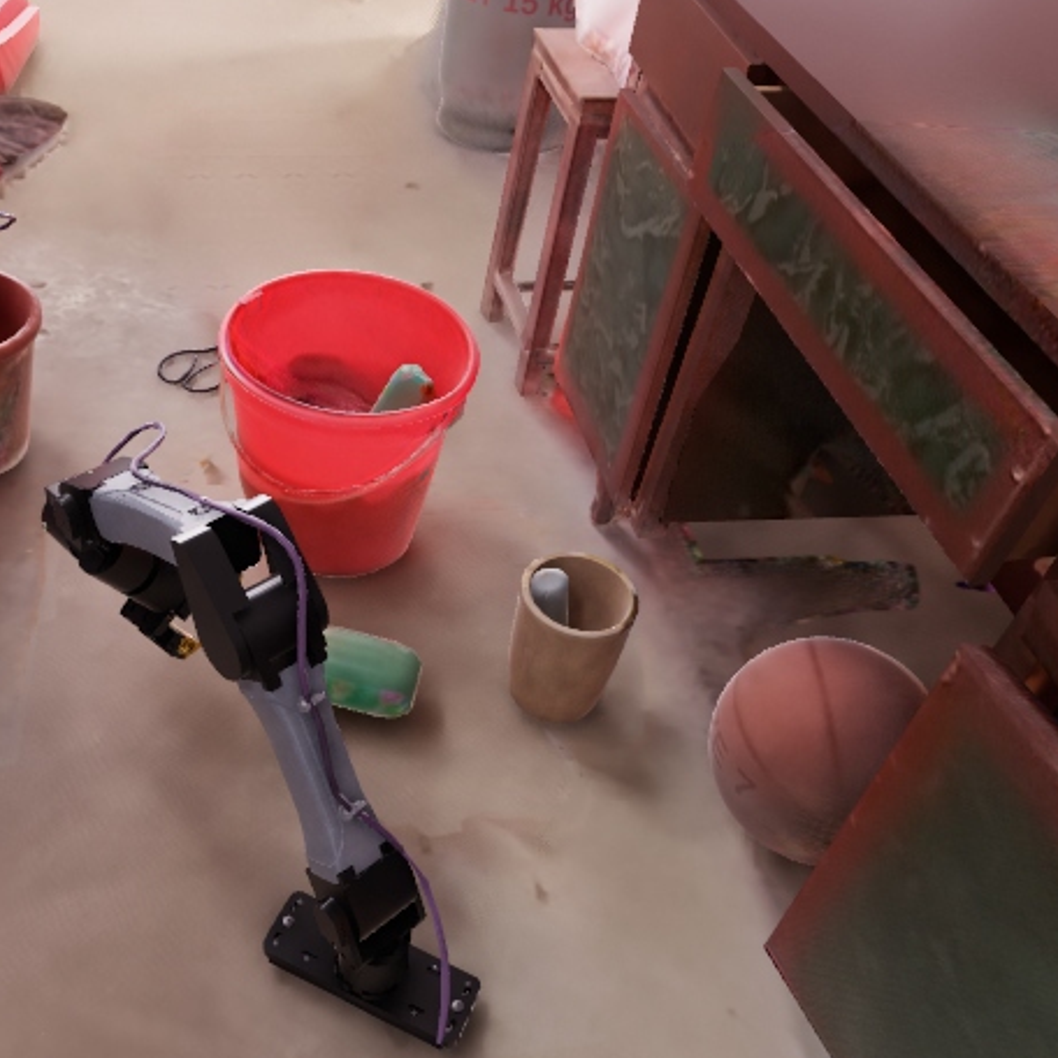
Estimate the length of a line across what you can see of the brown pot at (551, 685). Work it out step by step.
Physical span ≈ 19.5 cm
Opposite edges: (548, 721), (590, 554)
Span in the image = sqrt((590 - 548)^2 + (721 - 554)^2) = 172 px
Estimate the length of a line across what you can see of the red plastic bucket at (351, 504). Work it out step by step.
Physical span ≈ 27.5 cm
Opposite edges: (220, 370), (438, 460)
Span in the image = sqrt((438 - 220)^2 + (460 - 370)^2) = 236 px
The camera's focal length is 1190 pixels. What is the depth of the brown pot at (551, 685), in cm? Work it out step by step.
Depth = focal length * physical span / span in the image = 1190 * 19.5 / 172 = 134.9 cm
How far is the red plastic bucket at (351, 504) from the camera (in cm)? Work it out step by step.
Depth = focal length * physical span / span in the image = 1190 * 27.5 / 236 = 138.7 cm
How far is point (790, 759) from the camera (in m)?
1.136
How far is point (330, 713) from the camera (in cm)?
99.1
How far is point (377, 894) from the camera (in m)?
1.015
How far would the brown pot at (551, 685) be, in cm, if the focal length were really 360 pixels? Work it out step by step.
Depth = focal length * physical span / span in the image = 360 * 19.5 / 172 = 40.8 cm
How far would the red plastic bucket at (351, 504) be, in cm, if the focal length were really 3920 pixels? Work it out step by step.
Depth = focal length * physical span / span in the image = 3920 * 27.5 / 236 = 456.8 cm
